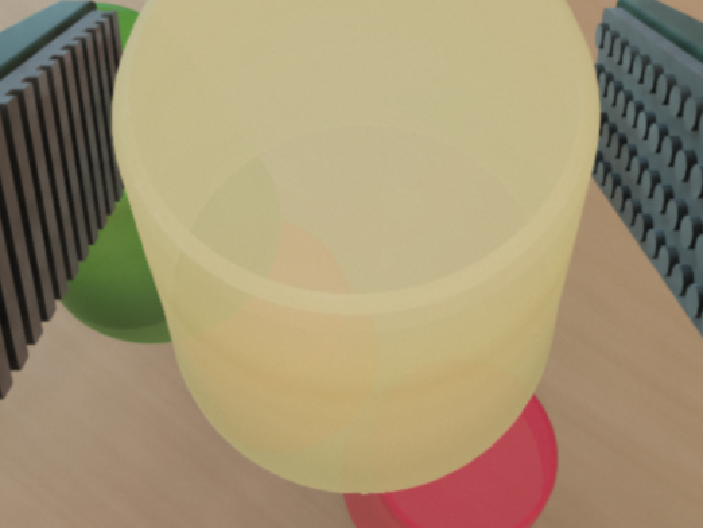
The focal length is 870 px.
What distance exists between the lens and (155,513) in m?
0.331

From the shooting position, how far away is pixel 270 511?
1.085 ft

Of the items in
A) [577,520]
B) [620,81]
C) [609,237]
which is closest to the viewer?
[620,81]

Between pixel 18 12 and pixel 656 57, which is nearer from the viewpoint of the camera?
pixel 656 57

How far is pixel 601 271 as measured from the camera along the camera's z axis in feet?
1.171

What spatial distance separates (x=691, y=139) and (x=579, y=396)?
272 millimetres

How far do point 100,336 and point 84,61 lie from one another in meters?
0.272

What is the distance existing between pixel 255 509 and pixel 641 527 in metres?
0.146

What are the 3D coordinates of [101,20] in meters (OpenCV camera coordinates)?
(-0.030, -0.029, 0.104)

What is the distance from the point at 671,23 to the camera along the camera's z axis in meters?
0.097

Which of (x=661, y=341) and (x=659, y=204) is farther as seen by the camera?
(x=661, y=341)

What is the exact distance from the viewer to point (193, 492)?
333mm

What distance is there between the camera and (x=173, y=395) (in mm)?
345

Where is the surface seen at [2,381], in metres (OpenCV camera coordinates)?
(-0.029, 0.010, 0.072)

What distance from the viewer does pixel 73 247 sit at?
92 millimetres

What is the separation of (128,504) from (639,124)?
0.937ft

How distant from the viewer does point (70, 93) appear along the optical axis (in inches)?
3.59
